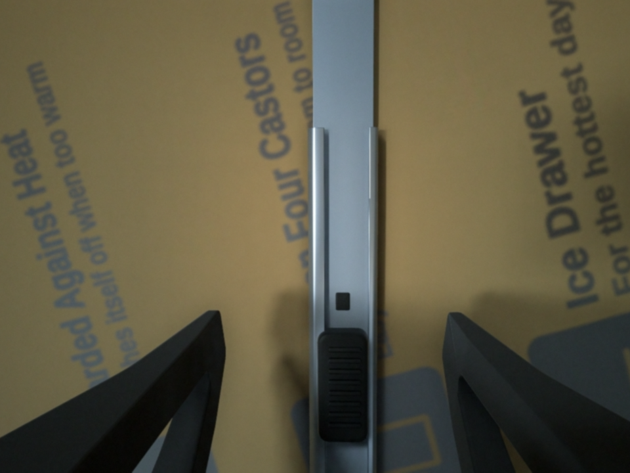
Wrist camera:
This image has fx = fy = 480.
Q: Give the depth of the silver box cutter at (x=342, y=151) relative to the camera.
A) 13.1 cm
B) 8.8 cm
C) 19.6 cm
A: A)
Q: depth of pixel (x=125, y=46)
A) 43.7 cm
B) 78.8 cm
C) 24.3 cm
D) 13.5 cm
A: D)
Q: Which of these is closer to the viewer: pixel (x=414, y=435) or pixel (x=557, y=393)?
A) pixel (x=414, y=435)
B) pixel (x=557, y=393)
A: B)
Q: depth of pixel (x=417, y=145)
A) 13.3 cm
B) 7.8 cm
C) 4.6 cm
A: A)
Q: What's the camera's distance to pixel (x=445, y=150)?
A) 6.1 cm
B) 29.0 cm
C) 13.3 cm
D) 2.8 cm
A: C)
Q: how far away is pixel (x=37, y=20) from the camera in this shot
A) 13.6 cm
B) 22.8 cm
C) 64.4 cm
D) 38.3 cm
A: A)
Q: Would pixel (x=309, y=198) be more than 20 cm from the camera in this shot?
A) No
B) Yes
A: A)
